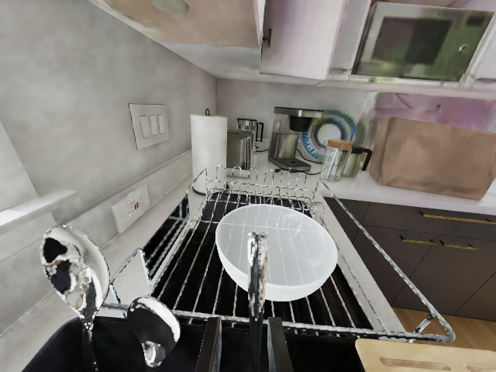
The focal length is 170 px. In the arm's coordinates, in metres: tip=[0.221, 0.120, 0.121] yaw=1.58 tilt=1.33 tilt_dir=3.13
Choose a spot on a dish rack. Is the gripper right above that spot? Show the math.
Dish rack: pixel (210, 294)
Where the gripper would land: below the picture
Error right in the picture ≈ -0.043 m
Error up in the picture ≈ 0.117 m
Picture right, in the arm's axes = (cos(yaw), sin(yaw)) = (cos(1.58), sin(1.58)) = (-0.009, 1.000)
Picture up, in the arm's axes = (-sin(yaw), cos(yaw)) = (-1.000, -0.009)
Move = error right × picture right + error up × picture up = -0.043 × (-0.009, 1.000) + 0.117 × (-1.000, -0.009) = (-0.117, -0.044) m
New position = tip + move = (0.221, 0.120) + (-0.117, -0.044) = (0.104, 0.076) m
Distance to move = √((-0.117)² + (-0.044)²) = 0.125 m
Lined up (within 0.02 m)? 0.125 ≥ 0.02, so no
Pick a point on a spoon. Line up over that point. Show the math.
Spoon: pixel (87, 291)
Where the gripper would land: below the picture
Error right in the picture ≈ -0.108 m
Error up in the picture ≈ 0.025 m
Picture right, in the arm's axes = (cos(yaw), sin(yaw)) = (cos(1.58), sin(1.58)) = (-0.009, 1.000)
Picture up, in the arm's axes = (-sin(yaw), cos(yaw)) = (-1.000, -0.009)
Move = error right × picture right + error up × picture up = -0.108 × (-0.009, 1.000) + 0.025 × (-1.000, -0.009) = (-0.024, -0.108) m
New position = tip + move = (0.221, 0.120) + (-0.024, -0.108) = (0.197, 0.012) m
Distance to move = √((-0.024)² + (-0.108)²) = 0.111 m
Lined up to begin with (within 0.02 m)? 0.111 ≥ 0.02, so no
